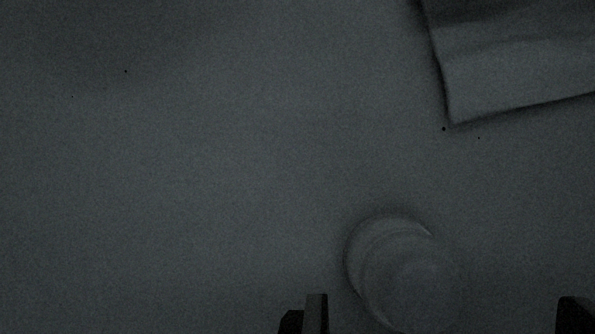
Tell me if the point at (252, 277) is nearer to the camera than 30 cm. Yes
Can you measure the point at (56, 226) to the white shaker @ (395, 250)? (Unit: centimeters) Roughly 16.6 cm
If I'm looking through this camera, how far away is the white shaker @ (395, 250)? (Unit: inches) Roughly 6.8 in
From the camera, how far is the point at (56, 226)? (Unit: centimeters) Roughly 24.3 cm
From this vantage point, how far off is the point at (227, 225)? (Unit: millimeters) Roughly 238 mm
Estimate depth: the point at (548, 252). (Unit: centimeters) Roughly 22.9 cm
